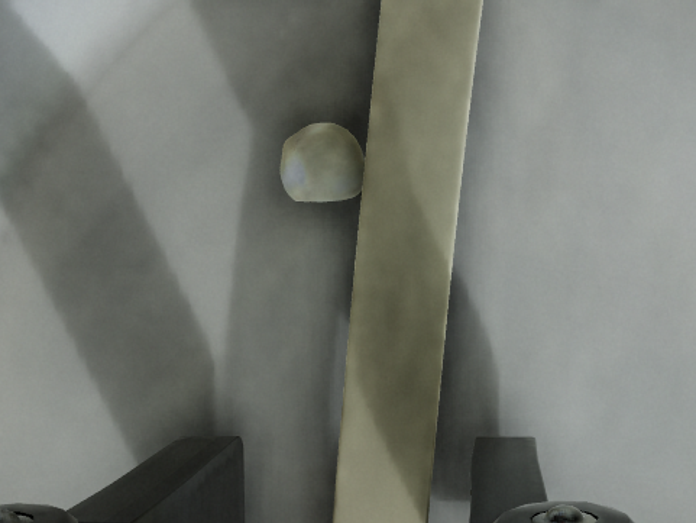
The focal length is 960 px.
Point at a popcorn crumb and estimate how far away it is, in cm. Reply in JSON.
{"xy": [336, 154], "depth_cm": 11.1}
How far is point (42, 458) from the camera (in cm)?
12.4
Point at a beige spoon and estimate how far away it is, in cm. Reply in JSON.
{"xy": [401, 202], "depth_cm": 11.1}
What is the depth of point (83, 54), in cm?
11.9
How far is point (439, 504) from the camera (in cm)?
12.4
